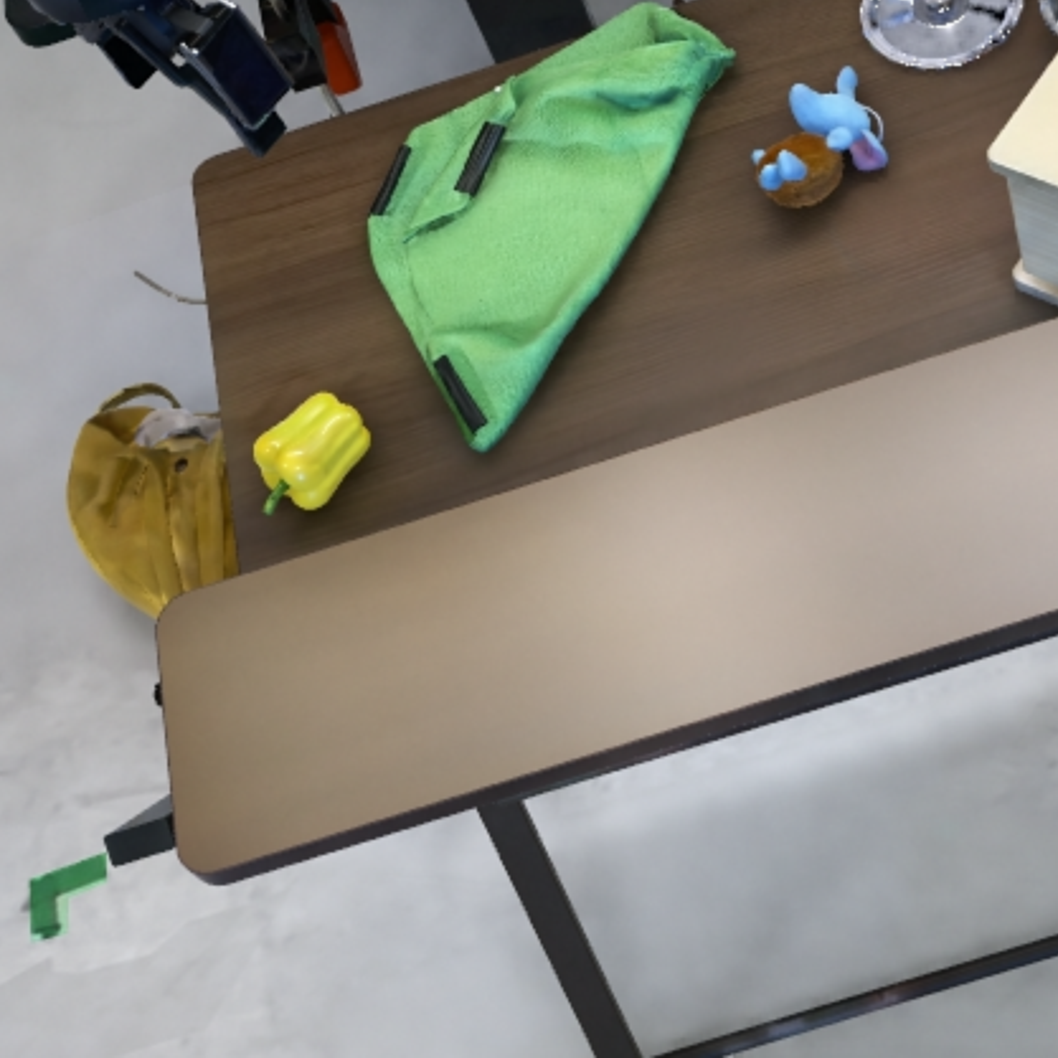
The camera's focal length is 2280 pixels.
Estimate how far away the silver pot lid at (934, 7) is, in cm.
138.8
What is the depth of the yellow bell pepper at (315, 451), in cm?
127.1
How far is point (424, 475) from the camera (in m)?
1.264
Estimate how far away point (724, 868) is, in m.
1.864
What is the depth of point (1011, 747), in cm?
186.7
